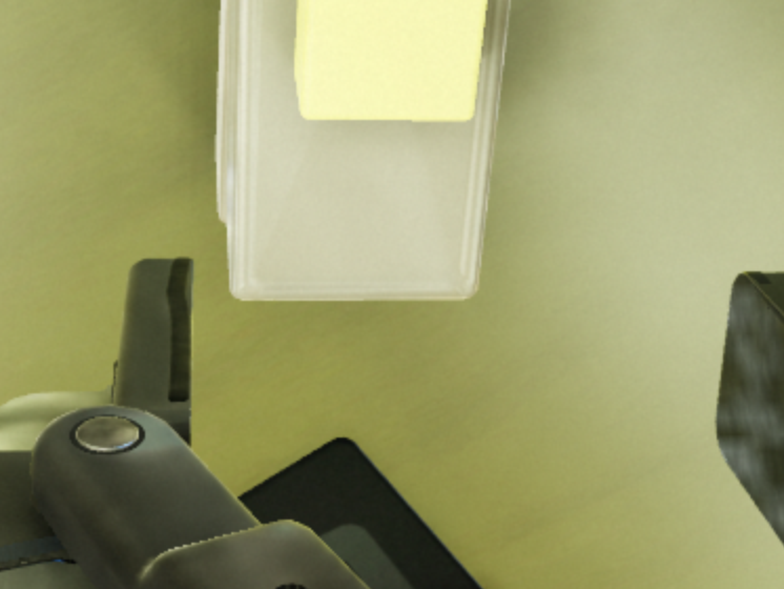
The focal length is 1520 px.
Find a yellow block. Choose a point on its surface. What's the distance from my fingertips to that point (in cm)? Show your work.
Where the fingertips would meet: at (451, 331), depth ≈ 17.1 cm
Yellow block: at (370, 13), depth ≈ 23.5 cm
Ahead = object depth - fingertip depth = 23.5 - 17.1 = 6.4 cm
Right of the fingertips ≈ -0.3 cm
Down from the fingertips ≈ -4.0 cm
Straight-line distance = √(ahead² + right² + down²) = √(6.4² + (-0.3)² + (-4.0)²) = 7.6 cm
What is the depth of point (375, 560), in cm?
38.7
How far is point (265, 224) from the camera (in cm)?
27.4
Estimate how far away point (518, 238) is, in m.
0.343
